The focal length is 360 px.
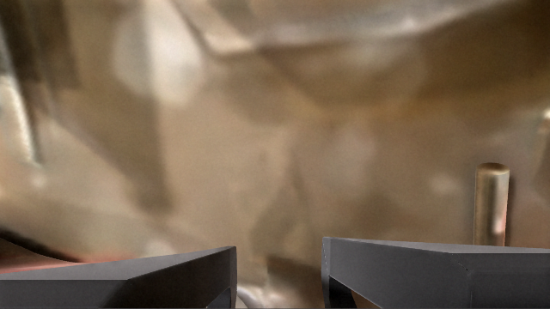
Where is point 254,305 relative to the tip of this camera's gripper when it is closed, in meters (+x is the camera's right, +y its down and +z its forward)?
(-0.009, 0.022, 0.021)

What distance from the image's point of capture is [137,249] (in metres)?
0.122

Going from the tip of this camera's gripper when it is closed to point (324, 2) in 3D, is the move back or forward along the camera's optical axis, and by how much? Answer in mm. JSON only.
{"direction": "back", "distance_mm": 17}

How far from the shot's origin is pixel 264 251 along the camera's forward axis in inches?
4.83

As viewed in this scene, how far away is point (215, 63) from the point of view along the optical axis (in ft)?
0.325

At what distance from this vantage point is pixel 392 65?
100 millimetres

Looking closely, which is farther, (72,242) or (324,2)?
(72,242)

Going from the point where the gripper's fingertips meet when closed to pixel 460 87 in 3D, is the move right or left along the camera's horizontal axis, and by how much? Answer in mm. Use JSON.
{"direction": "right", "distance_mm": 51}

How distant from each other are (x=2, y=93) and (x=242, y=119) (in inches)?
2.69

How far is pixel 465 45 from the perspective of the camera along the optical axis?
0.320 ft

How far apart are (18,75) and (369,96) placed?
3.88 inches

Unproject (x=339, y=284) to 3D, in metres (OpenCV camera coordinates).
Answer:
(0.017, 0.035, 0.096)

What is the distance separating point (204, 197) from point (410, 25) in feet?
0.257

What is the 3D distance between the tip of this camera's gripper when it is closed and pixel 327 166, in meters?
0.033

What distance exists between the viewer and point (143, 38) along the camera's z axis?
9.7cm

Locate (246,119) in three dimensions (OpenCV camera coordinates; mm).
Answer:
(-8, -10, 105)

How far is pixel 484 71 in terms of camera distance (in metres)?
0.100

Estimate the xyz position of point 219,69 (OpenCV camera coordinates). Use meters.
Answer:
(-0.015, -0.023, 0.100)

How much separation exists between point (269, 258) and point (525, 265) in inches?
3.83

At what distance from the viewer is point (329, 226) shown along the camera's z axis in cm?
11.9

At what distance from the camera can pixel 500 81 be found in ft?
0.333

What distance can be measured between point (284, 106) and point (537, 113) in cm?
7.4

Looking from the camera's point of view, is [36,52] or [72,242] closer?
[36,52]

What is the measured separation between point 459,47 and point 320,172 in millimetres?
52

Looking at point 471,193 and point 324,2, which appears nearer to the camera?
point 324,2
